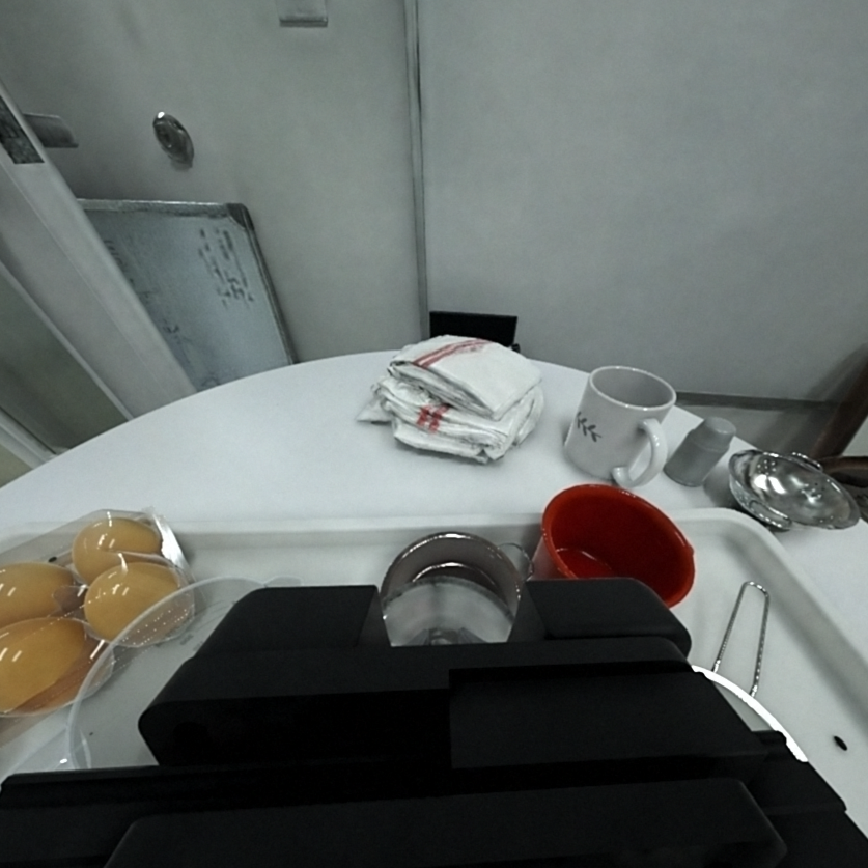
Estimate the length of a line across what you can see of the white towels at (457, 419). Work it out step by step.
True size: about 23.2 cm
Endpoints: (360, 413), (535, 425)
Size in the image = sqrt((535 - 360)^2 + (425 - 413)^2) = 175 px
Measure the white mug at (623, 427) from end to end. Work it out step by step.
True size: about 12.0 cm
Endpoints: (606, 477), (643, 371)
Size in the image = sqrt((643 - 606)^2 + (477 - 371)^2) = 112 px
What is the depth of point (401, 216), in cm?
60.3
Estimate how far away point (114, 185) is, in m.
0.606
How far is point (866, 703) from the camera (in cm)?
19.7
